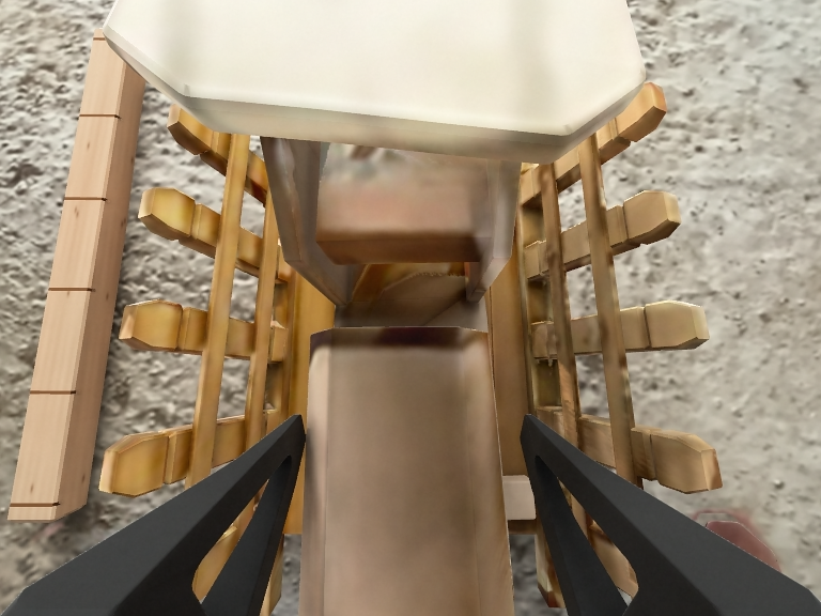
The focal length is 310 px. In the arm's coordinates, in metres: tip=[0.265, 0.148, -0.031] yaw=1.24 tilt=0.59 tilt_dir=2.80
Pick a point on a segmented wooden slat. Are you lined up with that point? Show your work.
Segmented wooden slat: at (59, 442)
Going straight down, the gripper lands at: (411, 404)
Gap right in the image ~ -0.264 m
Gap up in the image ~ -0.038 m
Image right, in the arm's axes = (cos(yaw), sin(yaw)) = (cos(1.24), sin(1.24)) = (0.325, 0.946)
Image up, in the arm's axes = (-sin(yaw), cos(yaw)) = (-0.946, 0.325)
Move = gap right * image right + gap up * image up = -0.264 * (0.325, 0.946) + (-0.038) * (-0.946, 0.325) = (-0.050, -0.262) m
Goal = tip + move = (0.265, 0.148) + (-0.050, -0.262) = (0.215, -0.114) m
Distance to move = sqrt((-0.050)**2 + (-0.262)**2) = 0.267 m
Lined up (within 0.02 m)? 0.267 >= 0.02, so no
